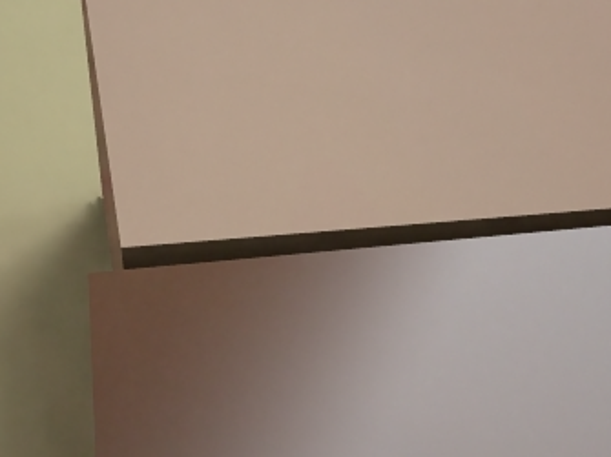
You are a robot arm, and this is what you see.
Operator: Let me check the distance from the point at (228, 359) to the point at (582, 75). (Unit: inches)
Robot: 6.4 inches
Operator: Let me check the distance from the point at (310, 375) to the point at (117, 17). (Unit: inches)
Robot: 6.6 inches
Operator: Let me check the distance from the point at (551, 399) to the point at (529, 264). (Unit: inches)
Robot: 1.9 inches
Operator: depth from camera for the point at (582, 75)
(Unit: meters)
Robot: 0.445 meters
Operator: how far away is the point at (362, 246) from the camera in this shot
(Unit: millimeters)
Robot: 398 millimeters
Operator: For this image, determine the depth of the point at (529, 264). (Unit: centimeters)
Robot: 38.4 centimeters
